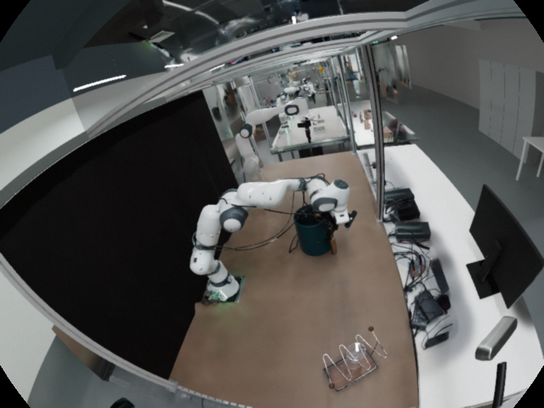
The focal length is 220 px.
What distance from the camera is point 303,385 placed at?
0.700m

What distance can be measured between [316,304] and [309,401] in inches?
19.91

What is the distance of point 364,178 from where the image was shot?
1851 millimetres

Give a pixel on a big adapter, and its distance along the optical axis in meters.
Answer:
[431,304], 0.768 meters

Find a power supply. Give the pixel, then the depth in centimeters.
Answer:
(423,227), 113.8 centimeters

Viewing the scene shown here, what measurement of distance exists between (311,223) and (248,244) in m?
0.586

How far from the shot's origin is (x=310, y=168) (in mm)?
2284

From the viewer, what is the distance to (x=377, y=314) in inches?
34.42

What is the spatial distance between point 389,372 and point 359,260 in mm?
671

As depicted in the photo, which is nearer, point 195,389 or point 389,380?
point 389,380

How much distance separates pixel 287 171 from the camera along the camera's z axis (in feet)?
7.798

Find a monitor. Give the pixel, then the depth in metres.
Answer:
(490, 230), 0.679 metres

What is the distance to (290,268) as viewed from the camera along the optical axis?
1288 millimetres

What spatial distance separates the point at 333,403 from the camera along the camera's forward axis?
0.596 meters

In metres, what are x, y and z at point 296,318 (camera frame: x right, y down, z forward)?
(0.124, 0.581, 0.999)

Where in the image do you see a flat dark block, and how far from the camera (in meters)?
(442,286), 0.827 meters

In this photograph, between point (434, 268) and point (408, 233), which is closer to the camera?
point (434, 268)

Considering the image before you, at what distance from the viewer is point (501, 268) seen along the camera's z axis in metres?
0.572

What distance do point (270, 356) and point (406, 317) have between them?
671 mm

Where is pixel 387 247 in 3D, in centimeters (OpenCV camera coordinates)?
(70.0, 26.5, 118.0)

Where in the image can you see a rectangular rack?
(341, 368)
